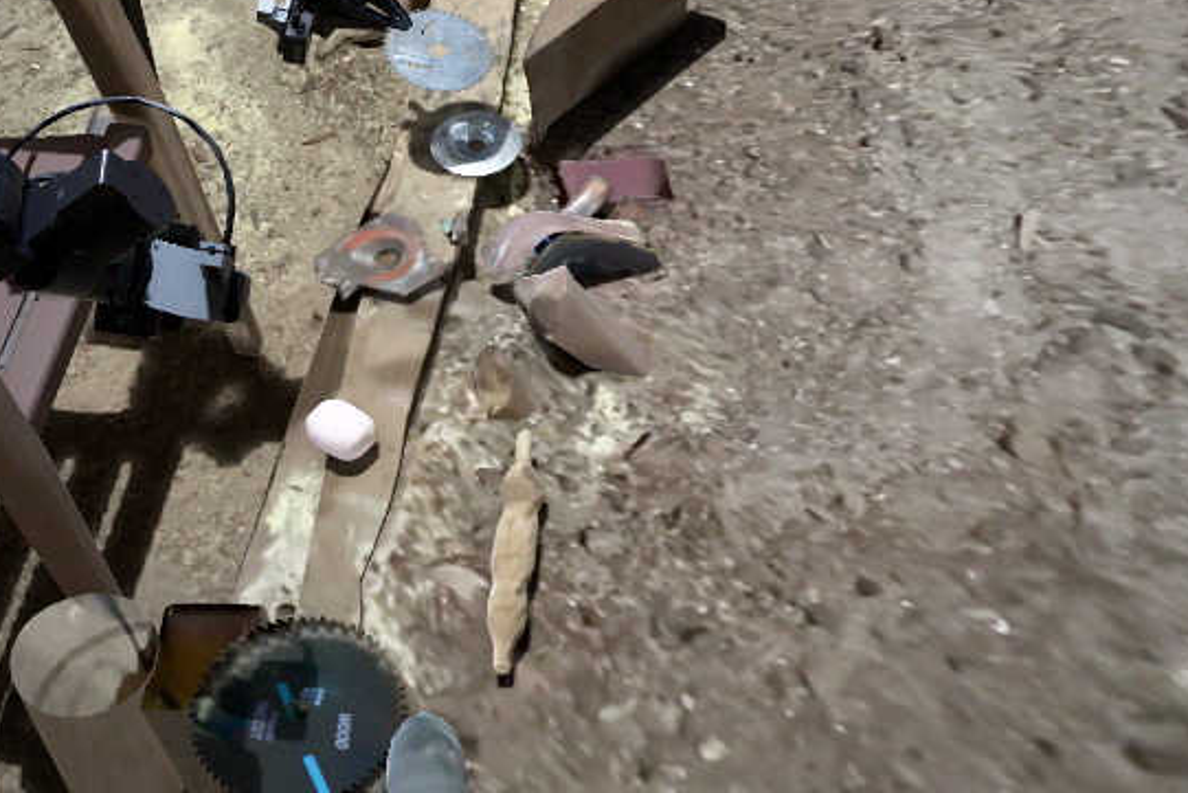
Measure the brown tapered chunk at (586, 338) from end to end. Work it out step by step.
Real size ≈ 13.0 cm
Opposite edges: (530, 277), (620, 375)
Apparent size = sqrt((620 - 530)^2 + (375 - 277)^2) = 133 px
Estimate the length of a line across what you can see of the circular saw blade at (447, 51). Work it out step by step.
Real size ≈ 11.2 cm
Opposite edges: (384, 51), (494, 51)
Apparent size = 494 - 384 = 110 px
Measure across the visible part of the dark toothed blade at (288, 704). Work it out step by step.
Real size ≈ 17.7 cm
Opposite edges: (191, 704), (406, 704)
Apparent size = 406 - 191 = 215 px
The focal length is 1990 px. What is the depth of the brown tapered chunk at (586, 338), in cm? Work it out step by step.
Distance from the camera = focal length * real size / apparent size = 1990 * 13.0 / 133 = 194.5 cm
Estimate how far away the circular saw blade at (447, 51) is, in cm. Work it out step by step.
Distance from the camera = focal length * real size / apparent size = 1990 * 11.2 / 110 = 202.6 cm
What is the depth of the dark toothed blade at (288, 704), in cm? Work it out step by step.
Distance from the camera = focal length * real size / apparent size = 1990 * 17.7 / 215 = 163.8 cm
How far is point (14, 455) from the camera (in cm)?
189.3
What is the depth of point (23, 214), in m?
1.483
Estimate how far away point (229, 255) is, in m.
1.551
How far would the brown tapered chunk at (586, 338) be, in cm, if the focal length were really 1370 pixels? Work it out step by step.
Distance from the camera = focal length * real size / apparent size = 1370 * 13.0 / 133 = 133.9 cm
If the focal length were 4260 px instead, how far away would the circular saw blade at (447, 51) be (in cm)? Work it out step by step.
Distance from the camera = focal length * real size / apparent size = 4260 * 11.2 / 110 = 433.7 cm
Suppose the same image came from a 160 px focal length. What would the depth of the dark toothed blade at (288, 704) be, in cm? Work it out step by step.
Distance from the camera = focal length * real size / apparent size = 160 * 17.7 / 215 = 13.2 cm
